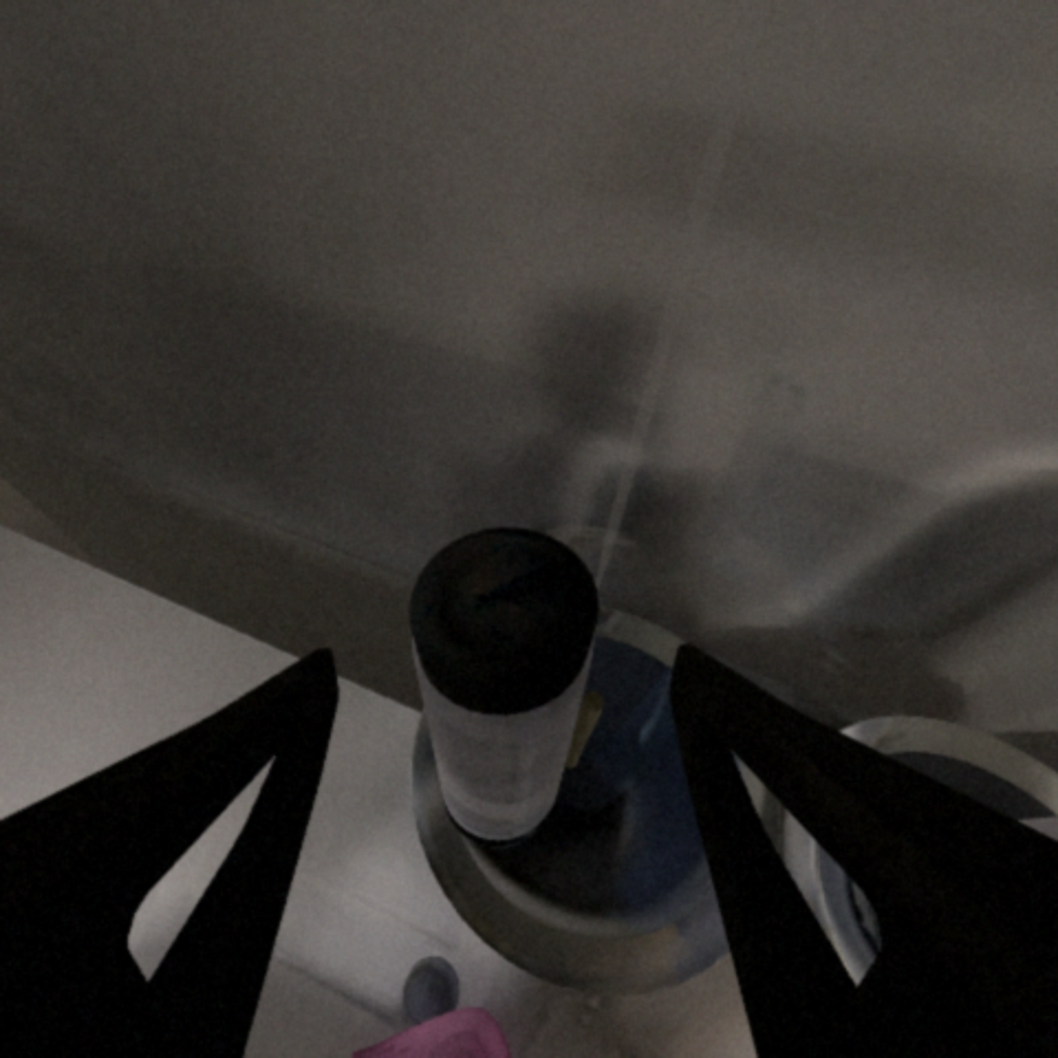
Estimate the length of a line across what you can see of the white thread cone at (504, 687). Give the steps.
Actual size ~ 3.3 cm
Opposite edges: (416, 675), (581, 698)
Size in pixels = sqrt((581 - 416)**2 + (698 - 675)**2) = 167 px
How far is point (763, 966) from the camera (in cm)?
7.9
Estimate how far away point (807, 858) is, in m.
0.191
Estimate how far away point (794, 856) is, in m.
0.188
